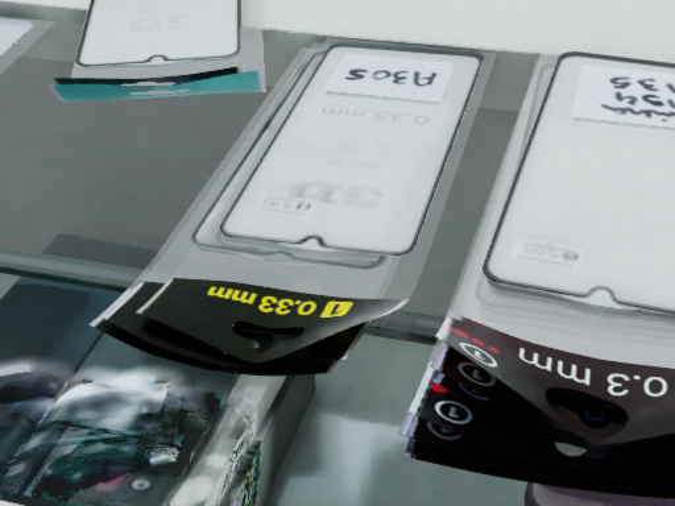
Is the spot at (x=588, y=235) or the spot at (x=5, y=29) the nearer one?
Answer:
spot at (x=588, y=235)
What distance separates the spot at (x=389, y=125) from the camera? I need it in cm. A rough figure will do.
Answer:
46
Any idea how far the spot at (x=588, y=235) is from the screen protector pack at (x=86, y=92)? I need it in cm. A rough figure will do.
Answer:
22
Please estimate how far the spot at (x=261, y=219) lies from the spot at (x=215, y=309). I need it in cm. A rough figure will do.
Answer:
5
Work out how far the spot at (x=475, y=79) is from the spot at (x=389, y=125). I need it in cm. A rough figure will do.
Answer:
5
